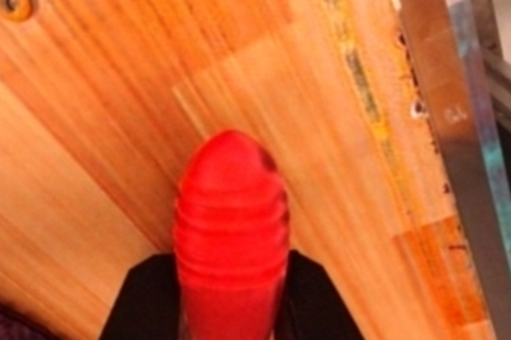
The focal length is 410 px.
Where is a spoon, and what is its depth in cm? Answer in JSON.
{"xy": [249, 246], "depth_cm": 7.7}
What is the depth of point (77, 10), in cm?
8.1
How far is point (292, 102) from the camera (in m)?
0.093
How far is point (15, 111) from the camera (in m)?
0.094
